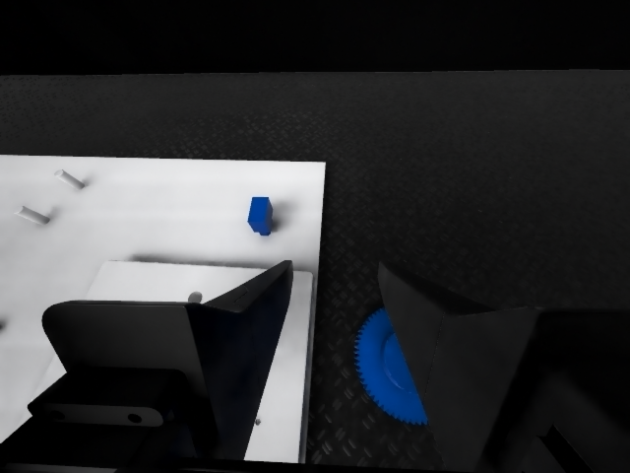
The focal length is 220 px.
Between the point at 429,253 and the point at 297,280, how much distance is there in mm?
105

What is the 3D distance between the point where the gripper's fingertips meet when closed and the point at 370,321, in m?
0.053

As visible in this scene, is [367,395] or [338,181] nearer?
[367,395]

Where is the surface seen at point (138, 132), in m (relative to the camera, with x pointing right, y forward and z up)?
(-0.202, 0.248, 0.119)

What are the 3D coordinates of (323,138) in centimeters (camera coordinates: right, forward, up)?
(0.9, 23.1, 10.4)

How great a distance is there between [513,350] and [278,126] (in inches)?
10.23

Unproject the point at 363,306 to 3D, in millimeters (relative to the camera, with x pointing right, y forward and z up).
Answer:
(35, 154, -50)

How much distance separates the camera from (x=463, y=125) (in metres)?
0.228

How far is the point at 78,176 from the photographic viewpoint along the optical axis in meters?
0.211

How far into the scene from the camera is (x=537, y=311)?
0.115 feet

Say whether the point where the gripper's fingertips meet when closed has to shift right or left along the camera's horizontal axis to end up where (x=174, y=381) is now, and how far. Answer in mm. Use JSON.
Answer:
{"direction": "left", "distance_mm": 37}

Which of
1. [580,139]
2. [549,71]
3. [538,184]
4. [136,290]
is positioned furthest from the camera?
[549,71]

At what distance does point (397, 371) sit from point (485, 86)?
1.069 ft

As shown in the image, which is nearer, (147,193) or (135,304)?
(135,304)

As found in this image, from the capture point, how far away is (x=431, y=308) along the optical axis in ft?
0.208

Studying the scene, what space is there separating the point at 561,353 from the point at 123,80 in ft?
1.502

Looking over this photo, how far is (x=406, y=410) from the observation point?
0.119 m

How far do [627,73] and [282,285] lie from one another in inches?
18.22

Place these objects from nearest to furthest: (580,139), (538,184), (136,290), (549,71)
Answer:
1. (136,290)
2. (538,184)
3. (580,139)
4. (549,71)

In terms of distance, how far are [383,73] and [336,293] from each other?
28.2cm

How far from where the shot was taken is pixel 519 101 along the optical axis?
0.790 ft

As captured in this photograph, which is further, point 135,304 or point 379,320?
point 379,320

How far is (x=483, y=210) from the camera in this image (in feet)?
0.602

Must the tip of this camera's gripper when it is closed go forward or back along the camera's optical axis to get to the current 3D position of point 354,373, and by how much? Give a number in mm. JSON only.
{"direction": "forward", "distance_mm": 24}

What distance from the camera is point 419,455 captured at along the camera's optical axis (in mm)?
118

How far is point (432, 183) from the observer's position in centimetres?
19.8

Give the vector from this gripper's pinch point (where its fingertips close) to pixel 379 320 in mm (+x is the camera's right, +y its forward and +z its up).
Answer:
(31, 27, -37)
